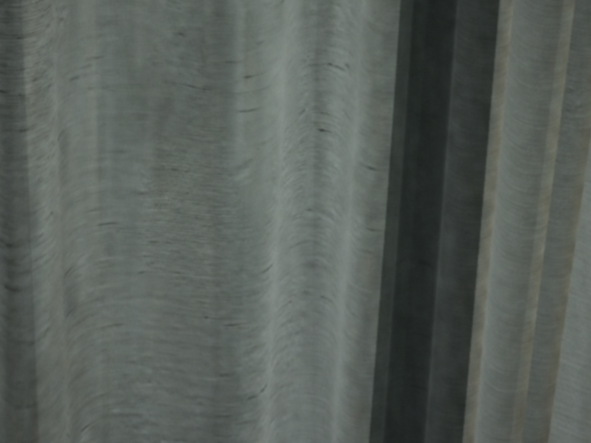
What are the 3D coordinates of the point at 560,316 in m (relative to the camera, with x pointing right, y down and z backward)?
(0.292, 0.104, -2.345)

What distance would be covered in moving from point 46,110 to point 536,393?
2.461ft

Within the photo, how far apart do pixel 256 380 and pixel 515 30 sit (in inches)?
17.72

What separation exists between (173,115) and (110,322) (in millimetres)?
252

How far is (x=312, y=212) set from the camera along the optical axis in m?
2.217

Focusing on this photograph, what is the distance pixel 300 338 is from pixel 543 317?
0.888ft

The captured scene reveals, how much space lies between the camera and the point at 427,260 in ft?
7.014

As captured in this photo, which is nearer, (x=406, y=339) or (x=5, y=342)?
(x=5, y=342)

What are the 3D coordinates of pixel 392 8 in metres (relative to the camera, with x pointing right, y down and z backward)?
(0.089, -0.195, -1.959)

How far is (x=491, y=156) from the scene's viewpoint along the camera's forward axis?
1983 millimetres

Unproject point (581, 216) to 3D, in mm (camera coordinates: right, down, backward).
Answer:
(324, -6, -2421)

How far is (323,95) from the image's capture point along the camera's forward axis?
214.6 centimetres

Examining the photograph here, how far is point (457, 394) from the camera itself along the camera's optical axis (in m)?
2.105

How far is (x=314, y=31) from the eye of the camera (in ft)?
6.921

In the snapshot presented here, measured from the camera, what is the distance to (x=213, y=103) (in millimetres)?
2022

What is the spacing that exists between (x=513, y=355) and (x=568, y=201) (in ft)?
0.584

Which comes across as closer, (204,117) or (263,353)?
(204,117)

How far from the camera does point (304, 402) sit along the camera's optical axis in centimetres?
234.1

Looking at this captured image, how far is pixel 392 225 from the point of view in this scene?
207.8cm

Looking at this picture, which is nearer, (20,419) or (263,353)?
(20,419)

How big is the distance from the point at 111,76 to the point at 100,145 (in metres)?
0.075
